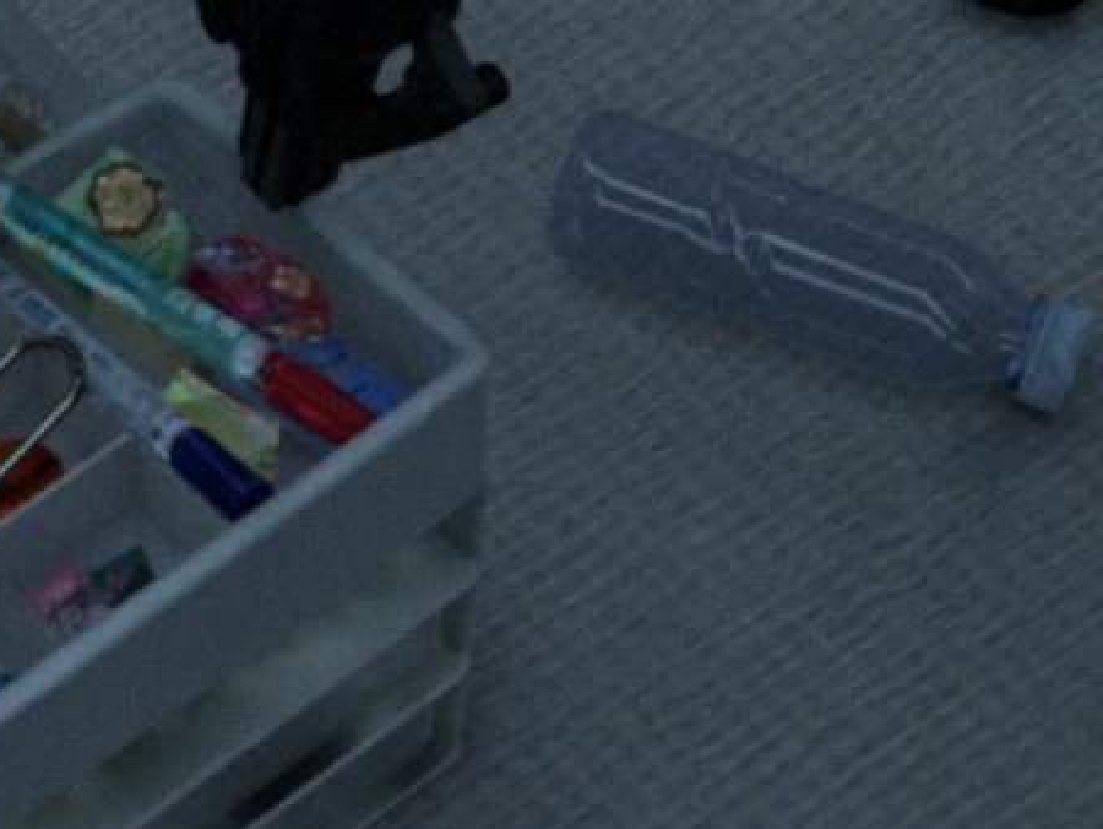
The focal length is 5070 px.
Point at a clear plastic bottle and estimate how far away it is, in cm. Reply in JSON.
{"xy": [729, 202], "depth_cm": 166.9}
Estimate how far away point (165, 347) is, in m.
1.458
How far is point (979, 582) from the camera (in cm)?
166.2
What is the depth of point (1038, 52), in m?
1.766
